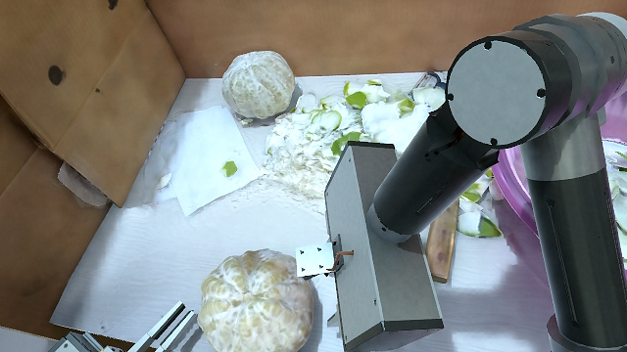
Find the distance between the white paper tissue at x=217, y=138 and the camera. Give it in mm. About 622 mm.
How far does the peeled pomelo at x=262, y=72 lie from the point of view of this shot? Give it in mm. Its depth is about 569 mm.
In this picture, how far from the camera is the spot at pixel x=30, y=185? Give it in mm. I'd say 451 mm.
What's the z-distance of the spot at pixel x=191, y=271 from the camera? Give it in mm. Approximately 494 mm.
